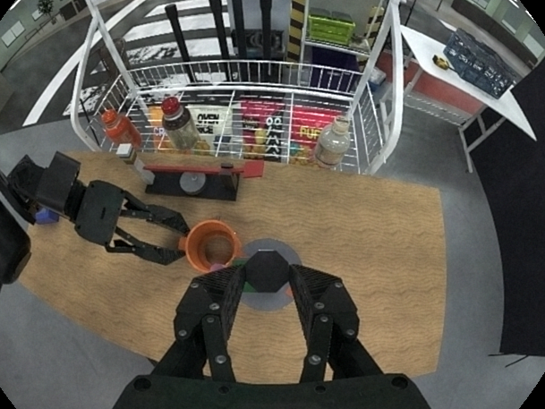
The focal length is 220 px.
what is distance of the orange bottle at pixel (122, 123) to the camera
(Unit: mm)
Approx. 401 mm
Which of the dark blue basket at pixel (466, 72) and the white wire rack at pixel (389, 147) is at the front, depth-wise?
The white wire rack
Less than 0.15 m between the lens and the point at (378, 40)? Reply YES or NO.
NO
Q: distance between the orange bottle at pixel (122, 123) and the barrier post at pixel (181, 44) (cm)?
Approx. 127.5 cm
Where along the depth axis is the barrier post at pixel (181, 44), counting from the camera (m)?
Approx. 1.199 m
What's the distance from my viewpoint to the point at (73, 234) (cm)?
Approx. 33.7 cm
